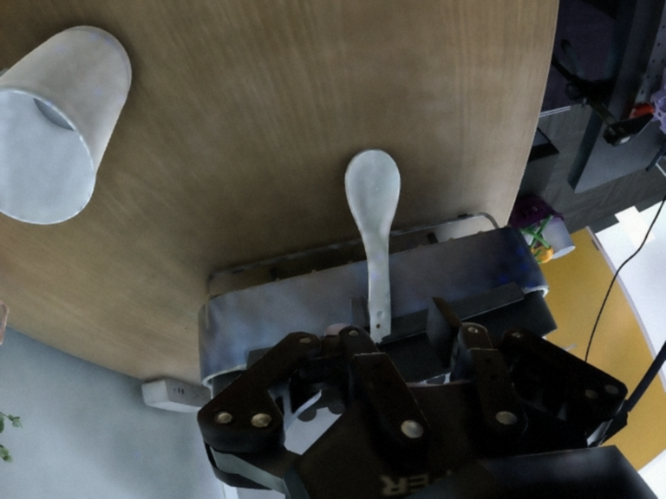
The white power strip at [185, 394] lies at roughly 63.5cm from the camera.
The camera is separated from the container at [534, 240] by 65.4cm.
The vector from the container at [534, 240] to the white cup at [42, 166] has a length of 82.0cm.
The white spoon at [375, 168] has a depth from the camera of 24.5cm.
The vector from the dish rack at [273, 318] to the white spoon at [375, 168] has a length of 13.7cm.
